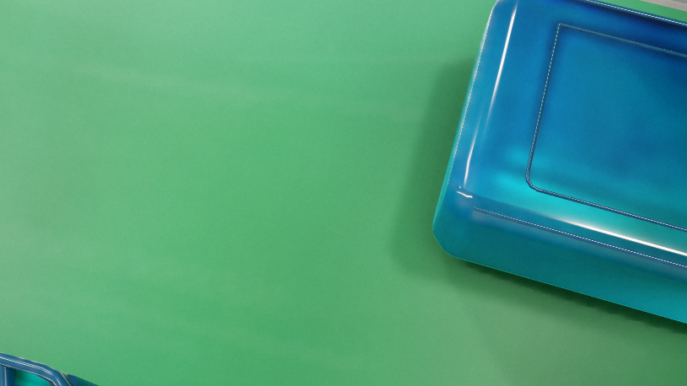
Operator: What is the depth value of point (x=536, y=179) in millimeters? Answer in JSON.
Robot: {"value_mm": 225}
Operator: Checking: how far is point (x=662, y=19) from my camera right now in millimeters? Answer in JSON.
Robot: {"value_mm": 247}
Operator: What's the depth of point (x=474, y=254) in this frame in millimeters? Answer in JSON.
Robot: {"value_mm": 250}
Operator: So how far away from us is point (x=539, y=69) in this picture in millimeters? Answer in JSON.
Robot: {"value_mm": 239}
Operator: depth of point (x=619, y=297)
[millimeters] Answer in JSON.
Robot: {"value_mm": 248}
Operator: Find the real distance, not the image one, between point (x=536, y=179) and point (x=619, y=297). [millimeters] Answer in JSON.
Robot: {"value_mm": 56}
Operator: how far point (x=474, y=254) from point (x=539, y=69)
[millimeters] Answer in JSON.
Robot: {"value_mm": 64}
